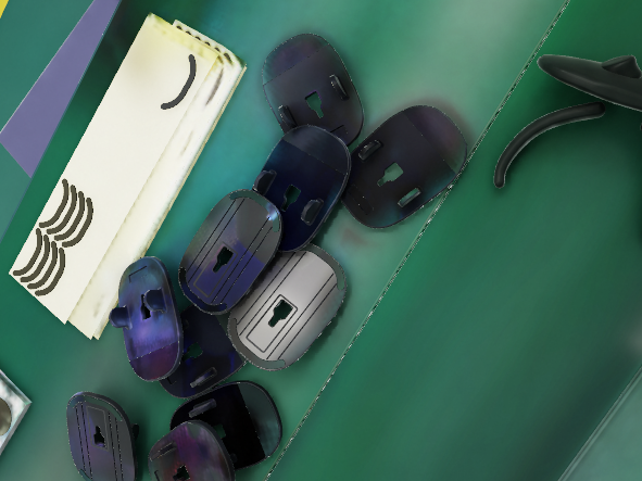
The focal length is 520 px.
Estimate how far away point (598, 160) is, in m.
0.46
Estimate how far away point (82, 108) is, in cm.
62.4
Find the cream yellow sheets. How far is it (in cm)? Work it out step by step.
Location: (127, 162)
Edge pixels: (34, 296), (183, 33)
Apparent size = sqrt((183 - 34)**2 + (296 - 33)**2) = 302 px
Physical size ~ 35.5 cm
Depth = focal length * physical size / apparent size = 520 * 35.5 / 302 = 61.1 cm
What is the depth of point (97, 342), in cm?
60.8
